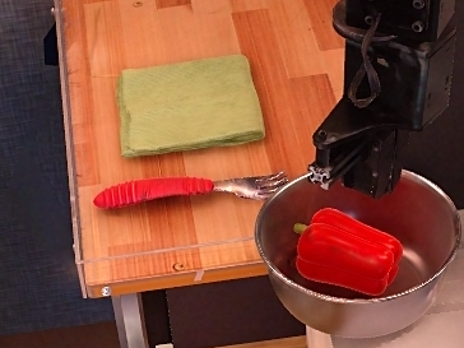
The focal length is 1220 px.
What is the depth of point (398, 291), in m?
0.725
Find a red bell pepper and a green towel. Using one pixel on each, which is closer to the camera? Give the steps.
Red bell pepper: at (332, 247), depth ≈ 70.5 cm
Green towel: at (193, 103), depth ≈ 90.5 cm
Compare the depths: 70.5 < 90.5
Answer: red bell pepper
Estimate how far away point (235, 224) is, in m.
0.818
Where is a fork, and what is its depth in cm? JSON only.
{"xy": [123, 198], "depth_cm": 83.1}
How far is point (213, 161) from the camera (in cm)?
86.8
